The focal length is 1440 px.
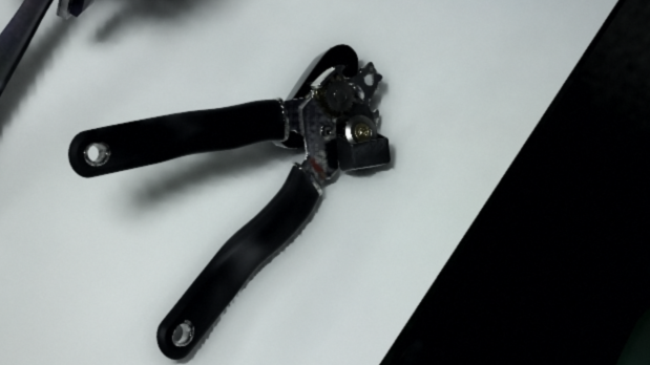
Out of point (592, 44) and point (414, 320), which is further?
point (592, 44)

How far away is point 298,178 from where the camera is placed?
820mm

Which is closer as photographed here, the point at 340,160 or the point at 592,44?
the point at 340,160

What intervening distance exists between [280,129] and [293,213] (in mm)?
48

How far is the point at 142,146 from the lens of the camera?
770 millimetres

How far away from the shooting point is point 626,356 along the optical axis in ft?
3.655

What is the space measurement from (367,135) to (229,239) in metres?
0.101

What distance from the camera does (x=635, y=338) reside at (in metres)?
1.120

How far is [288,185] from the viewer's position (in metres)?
0.819

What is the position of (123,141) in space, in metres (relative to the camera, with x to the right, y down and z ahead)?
(-0.107, -0.022, 0.762)

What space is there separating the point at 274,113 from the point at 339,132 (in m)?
0.050

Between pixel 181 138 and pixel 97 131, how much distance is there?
1.95 inches

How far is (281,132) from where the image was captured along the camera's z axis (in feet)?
2.668

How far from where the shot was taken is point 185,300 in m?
0.782

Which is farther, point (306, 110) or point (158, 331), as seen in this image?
point (306, 110)

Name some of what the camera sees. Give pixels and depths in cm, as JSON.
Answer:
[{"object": "black kitchen utensil", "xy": [318, 113], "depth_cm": 82.8}]

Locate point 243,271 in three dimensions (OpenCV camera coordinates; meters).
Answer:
(-0.045, 0.049, 0.801)

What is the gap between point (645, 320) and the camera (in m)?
1.126
